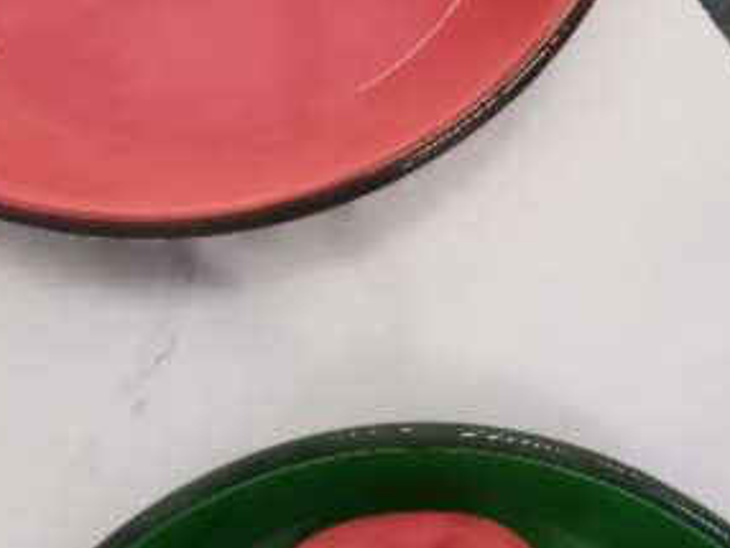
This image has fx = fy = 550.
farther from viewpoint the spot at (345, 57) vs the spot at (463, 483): The spot at (345, 57).
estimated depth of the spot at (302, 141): 6 in.
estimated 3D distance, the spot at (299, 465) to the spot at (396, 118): 3 in.
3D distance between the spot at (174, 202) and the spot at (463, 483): 4 in.
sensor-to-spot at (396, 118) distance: 6 in.
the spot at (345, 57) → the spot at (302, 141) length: 1 in.
